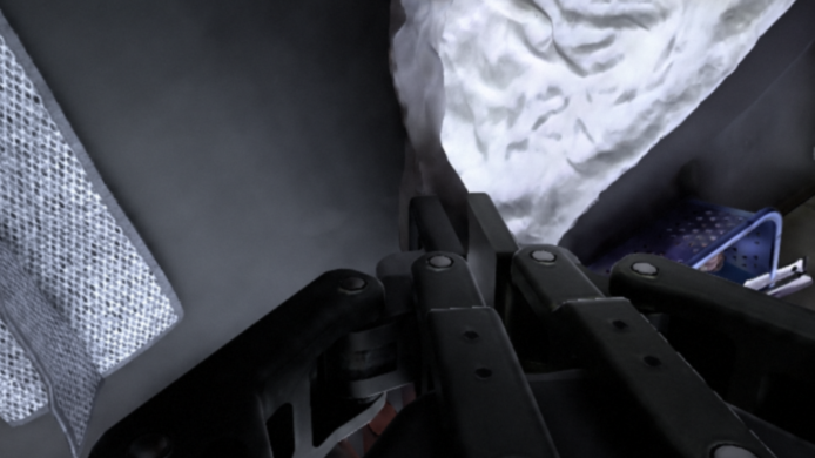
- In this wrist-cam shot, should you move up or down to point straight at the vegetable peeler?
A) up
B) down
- B
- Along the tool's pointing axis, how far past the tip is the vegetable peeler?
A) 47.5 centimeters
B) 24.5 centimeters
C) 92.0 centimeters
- B
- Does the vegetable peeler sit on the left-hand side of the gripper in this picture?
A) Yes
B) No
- B
